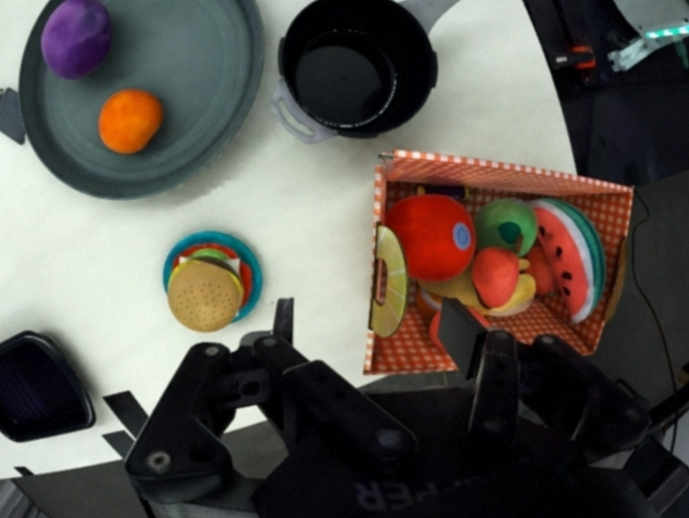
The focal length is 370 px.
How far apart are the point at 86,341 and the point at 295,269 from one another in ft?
0.88

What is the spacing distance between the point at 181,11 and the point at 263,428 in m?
1.41

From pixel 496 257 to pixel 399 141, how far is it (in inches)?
5.53

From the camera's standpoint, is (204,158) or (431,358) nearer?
(204,158)

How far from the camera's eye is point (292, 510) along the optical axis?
0.06 m

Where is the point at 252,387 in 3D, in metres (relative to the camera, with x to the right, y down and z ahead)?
(-0.027, 0.038, 0.103)

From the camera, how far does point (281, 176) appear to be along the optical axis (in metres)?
0.33

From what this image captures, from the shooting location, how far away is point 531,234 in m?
0.29

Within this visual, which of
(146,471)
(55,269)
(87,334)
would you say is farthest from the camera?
(87,334)

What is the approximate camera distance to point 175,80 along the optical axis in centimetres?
28.4

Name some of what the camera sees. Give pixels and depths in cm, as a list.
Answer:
- small black pot (382, 67): 31.4 cm
- red plush toy (448, 230): 28.5 cm
- black baking tray (15, 390): 35.3 cm
- toy burger top bun (196, 286): 28.5 cm

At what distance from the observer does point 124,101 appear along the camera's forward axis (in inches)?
9.77

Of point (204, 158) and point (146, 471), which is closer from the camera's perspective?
point (146, 471)

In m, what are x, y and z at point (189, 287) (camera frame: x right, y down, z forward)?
(-0.127, 0.023, 0.284)

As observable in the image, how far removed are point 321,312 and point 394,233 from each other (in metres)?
0.17

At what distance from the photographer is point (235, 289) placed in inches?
11.91

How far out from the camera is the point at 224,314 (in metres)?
0.30

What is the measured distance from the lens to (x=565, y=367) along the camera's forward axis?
0.11 metres
